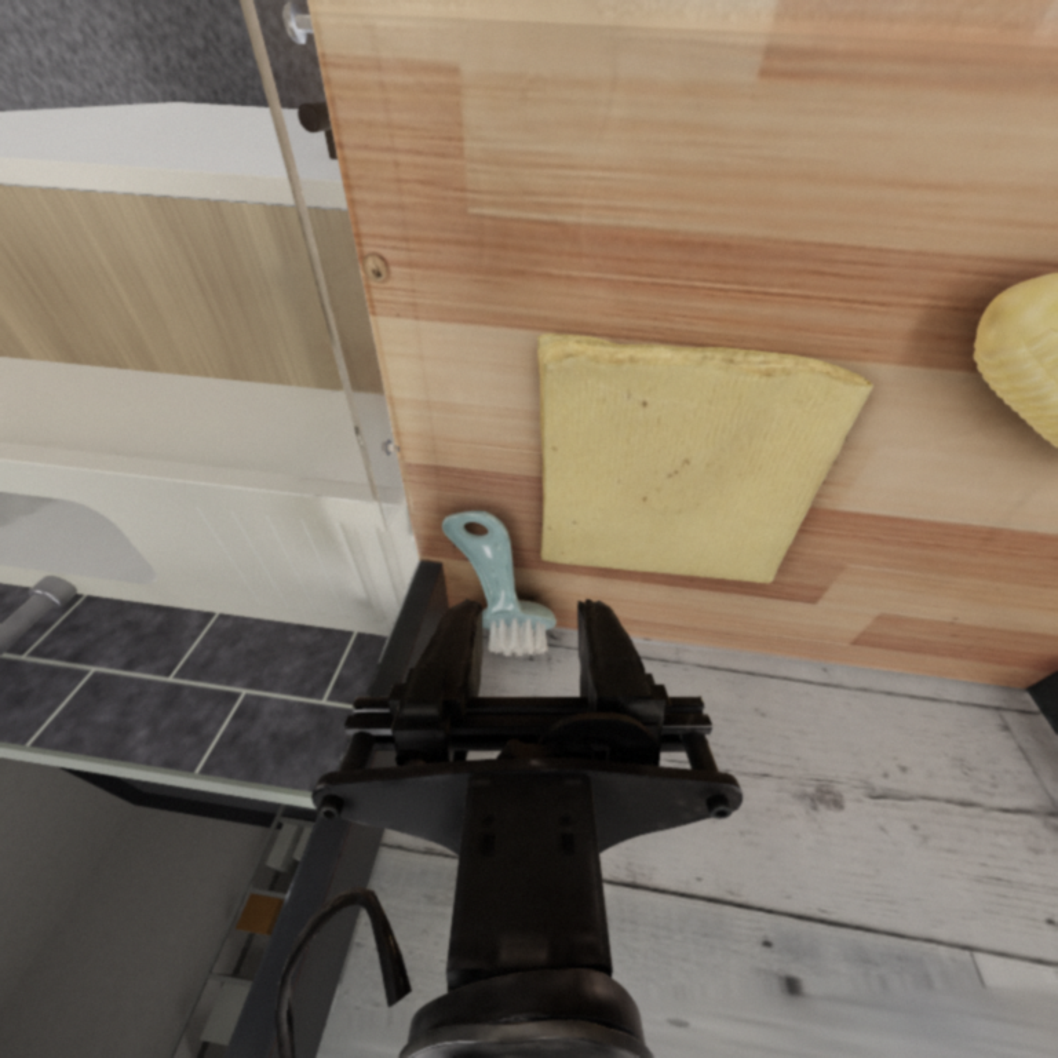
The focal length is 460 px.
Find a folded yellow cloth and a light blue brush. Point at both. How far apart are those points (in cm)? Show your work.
Folded yellow cloth: at (711, 436), depth ≈ 16.2 cm
Light blue brush: at (498, 579), depth ≈ 23.3 cm
Gap in the image plane ≈ 10.0 cm
Depth gap = 23.3 - 16.2 = 7.1 cm
Total distance = √(gap in the image plane² + depth gap²) = √(10.0² + 7.1²) = 12.3 cm
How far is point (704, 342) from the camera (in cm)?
14.7
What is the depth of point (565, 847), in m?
0.090
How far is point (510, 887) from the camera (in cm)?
8.4
